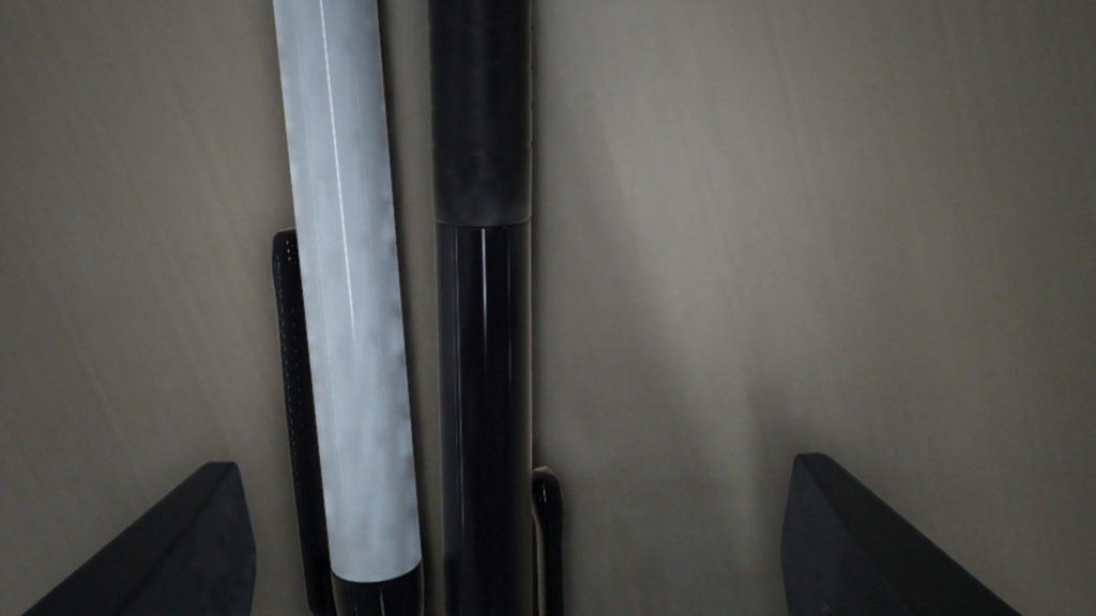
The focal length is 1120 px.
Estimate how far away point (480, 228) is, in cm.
11.8
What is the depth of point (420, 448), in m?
0.14
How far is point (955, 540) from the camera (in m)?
0.14
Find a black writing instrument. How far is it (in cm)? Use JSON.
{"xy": [474, 259], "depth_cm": 11.8}
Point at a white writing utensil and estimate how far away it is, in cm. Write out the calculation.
Pixel: (358, 486)
Endpoints: (277, 313), (401, 303)
Size in the image = √((401 − 277)² + (313 − 303)²) = 124 px
Physical size ≈ 1.4 cm
Distance = focal length × physical size ÷ size in the image = 1120 × 1.4 ÷ 124 = 12.6 cm
